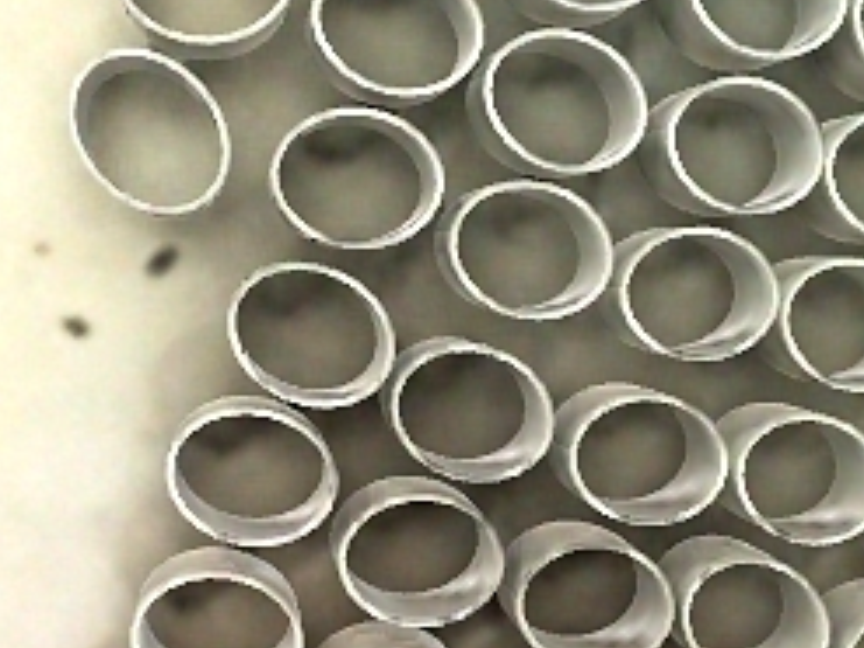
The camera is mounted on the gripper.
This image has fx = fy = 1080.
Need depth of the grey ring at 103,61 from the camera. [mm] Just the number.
205
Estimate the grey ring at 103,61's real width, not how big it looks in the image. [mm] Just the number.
35
